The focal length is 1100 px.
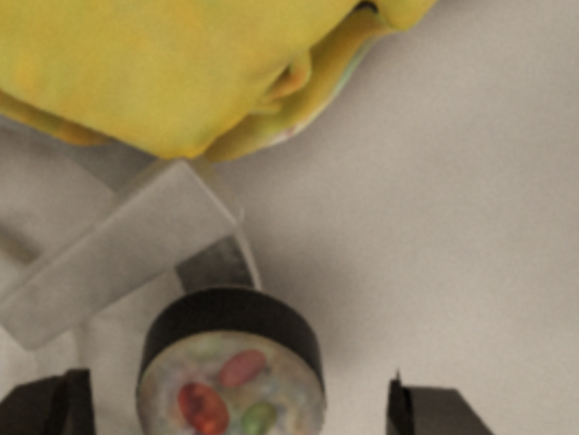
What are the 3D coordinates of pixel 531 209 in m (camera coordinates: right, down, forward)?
(0.047, -0.001, 0.213)

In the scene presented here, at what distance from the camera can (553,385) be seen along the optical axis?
23.0cm

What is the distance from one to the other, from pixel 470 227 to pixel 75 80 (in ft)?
0.274

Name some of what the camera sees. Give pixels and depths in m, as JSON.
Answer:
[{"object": "sushi roll toy", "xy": [202, 378], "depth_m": 0.191}]

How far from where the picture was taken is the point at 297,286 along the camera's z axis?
0.725 feet

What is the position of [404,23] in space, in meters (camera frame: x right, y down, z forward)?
(0.018, -0.031, 0.176)

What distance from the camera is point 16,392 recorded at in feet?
0.598

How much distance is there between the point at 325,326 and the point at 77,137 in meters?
0.067

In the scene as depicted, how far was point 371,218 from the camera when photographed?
215 millimetres

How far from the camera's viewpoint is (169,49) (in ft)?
0.553

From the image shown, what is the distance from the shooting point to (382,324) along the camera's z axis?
0.736 ft

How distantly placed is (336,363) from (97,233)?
64mm

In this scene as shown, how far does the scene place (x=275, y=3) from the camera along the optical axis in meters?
0.160

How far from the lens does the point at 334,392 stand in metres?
0.231

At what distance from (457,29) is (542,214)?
0.041 m
